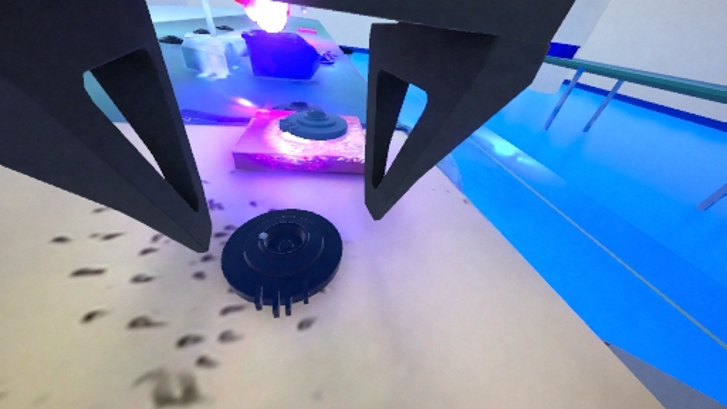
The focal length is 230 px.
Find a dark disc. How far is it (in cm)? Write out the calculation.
Position in the image: (301, 124)
Endpoints: (280, 124), (347, 124)
Size in the image = 347 - 280 = 67 px
True size ≈ 5.6 cm
Depth = focal length * true size / size in the image = 230 * 5.6 / 67 = 19.2 cm
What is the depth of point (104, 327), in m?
0.08
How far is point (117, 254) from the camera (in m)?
0.10
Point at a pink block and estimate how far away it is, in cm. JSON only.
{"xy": [298, 152], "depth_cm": 16.9}
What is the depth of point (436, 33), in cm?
6.2
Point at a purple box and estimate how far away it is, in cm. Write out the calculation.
Position in the image: (290, 61)
Endpoints: (248, 52), (319, 59)
Size in the image = sqrt((319 - 248)^2 + (59 - 52)^2) = 71 px
True size ≈ 10.9 cm
Depth = focal length * true size / size in the image = 230 * 10.9 / 71 = 35.3 cm
